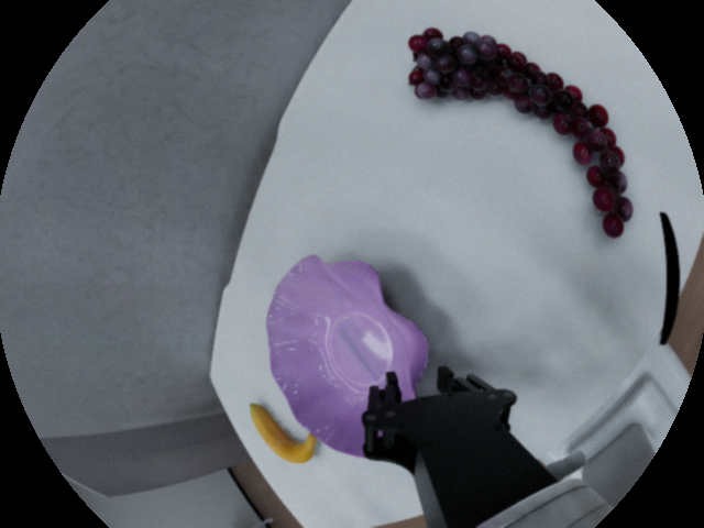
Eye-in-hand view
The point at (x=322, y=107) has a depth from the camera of 32.6 cm.
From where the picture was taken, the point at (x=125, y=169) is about 26.7 cm away.
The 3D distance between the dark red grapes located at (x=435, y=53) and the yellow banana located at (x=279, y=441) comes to 57.7 cm.
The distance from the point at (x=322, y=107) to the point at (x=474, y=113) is 23.5 cm.
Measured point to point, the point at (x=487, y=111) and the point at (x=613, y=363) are 24.9 cm apart.
